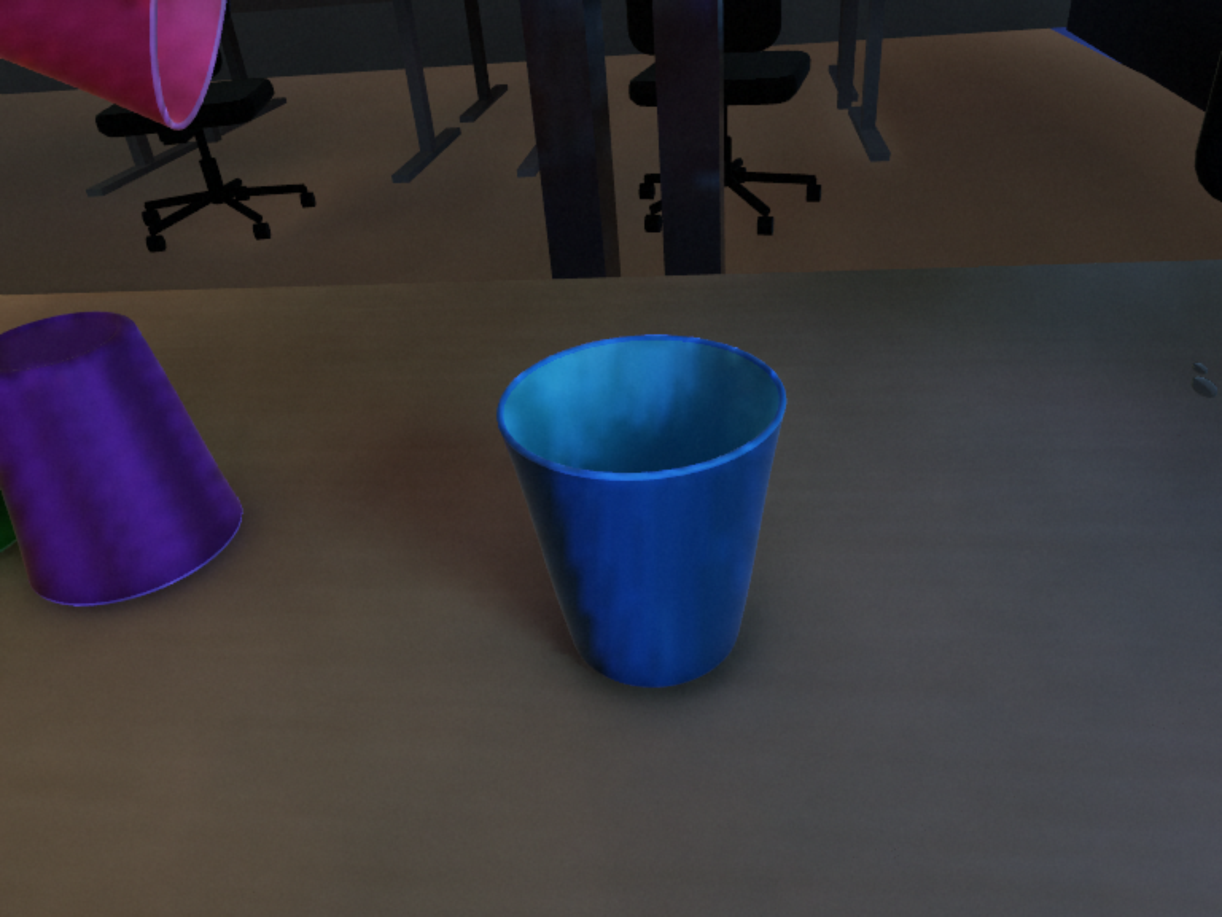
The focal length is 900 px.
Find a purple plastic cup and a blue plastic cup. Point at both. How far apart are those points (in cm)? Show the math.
Purple plastic cup: at (118, 441), depth ≈ 29.6 cm
Blue plastic cup: at (642, 464), depth ≈ 28.5 cm
Offset across the image ≈ 17.3 cm
Depth offset = 29.6 - 28.5 = 1.1 cm
Distance = √(offset across the image² + depth offset²) = √(17.3² + 1.1²) = 17.3 cm
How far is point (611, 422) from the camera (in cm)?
27.8
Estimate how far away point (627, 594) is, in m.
0.234
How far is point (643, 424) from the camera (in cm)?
28.0
